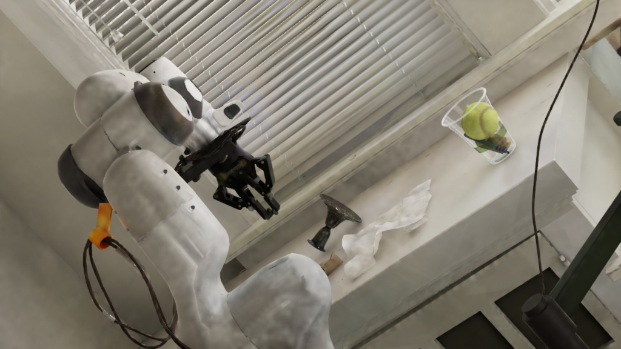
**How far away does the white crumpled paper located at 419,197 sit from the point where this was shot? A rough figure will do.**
Roughly 2.5 meters

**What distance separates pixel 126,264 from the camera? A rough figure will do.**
Roughly 3.0 meters

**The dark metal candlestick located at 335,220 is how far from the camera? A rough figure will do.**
Roughly 2.6 meters

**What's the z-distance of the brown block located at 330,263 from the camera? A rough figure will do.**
Roughly 2.5 meters

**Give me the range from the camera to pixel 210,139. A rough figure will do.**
Roughly 2.5 meters

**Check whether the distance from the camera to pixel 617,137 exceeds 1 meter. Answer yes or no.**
Yes

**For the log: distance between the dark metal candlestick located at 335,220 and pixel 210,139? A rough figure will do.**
Roughly 0.3 meters

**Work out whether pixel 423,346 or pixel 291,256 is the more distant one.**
Pixel 423,346

